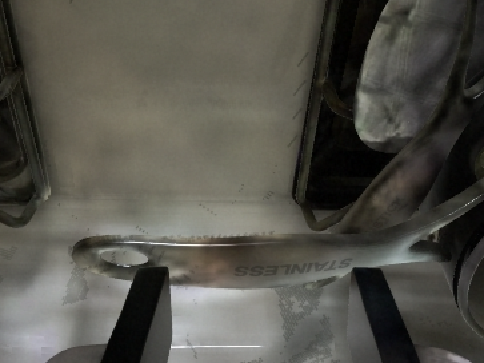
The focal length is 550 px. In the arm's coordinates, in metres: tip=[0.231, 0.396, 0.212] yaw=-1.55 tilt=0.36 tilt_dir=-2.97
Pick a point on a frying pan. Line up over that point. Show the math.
Frying pan: at (411, 175)
Where the gripper would land: above the picture
Offset right in the picture ≈ 0.076 m
Offset up in the picture ≈ -0.052 m
Picture right, in the arm's axes = (cos(yaw), sin(yaw)) = (cos(-1.55), sin(-1.55)) = (0.021, -1.000)
Picture up, in the arm's axes = (-sin(yaw), cos(yaw)) = (1.000, 0.021)
Move = offset right × picture right + offset up × picture up = 0.076 × (0.021, -1.000) + (-0.052) × (1.000, 0.021) = (-0.050, -0.077) m
Goal = tip + move = (0.231, 0.396) + (-0.050, -0.077) = (0.181, 0.319) m
Distance to move = √((-0.050)² + (-0.077)²) = 0.092 m
Lined up to begin with (within 0.02 m)? 0.092 ≥ 0.02, so no
